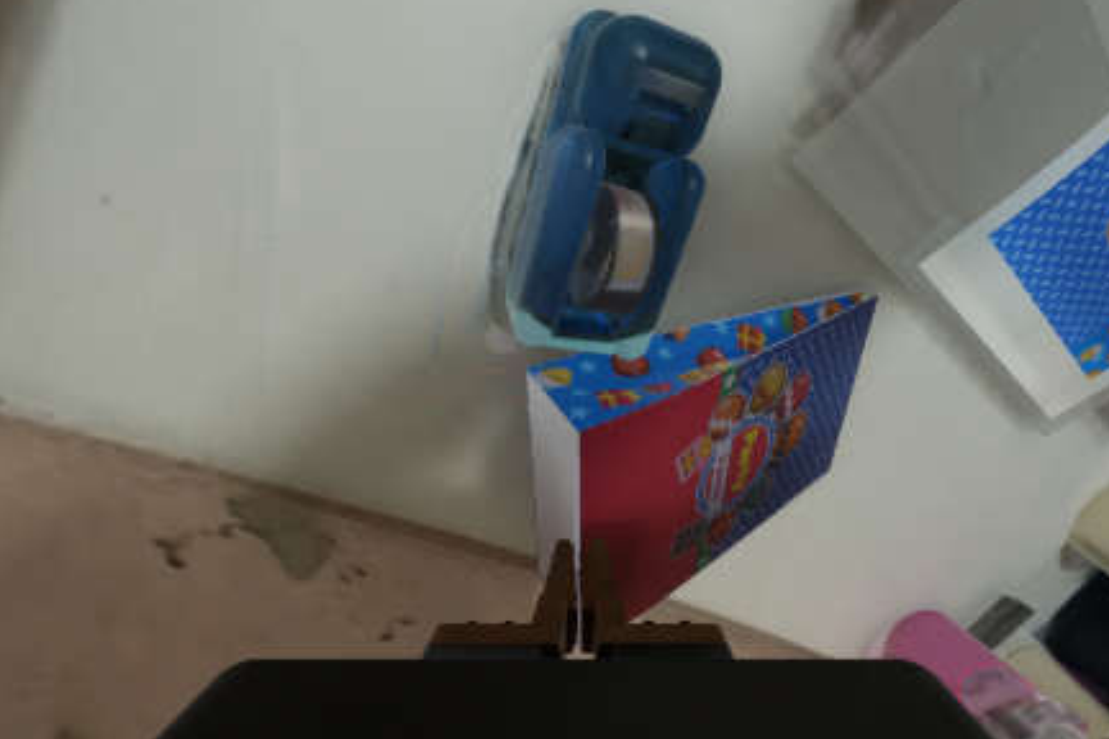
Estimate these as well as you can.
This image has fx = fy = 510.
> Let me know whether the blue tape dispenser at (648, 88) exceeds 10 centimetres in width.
no
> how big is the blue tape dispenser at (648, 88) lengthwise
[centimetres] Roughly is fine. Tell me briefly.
Looks like 11 centimetres.
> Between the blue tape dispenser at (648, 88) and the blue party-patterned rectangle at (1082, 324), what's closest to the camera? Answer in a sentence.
It looks like the blue tape dispenser is nearer.
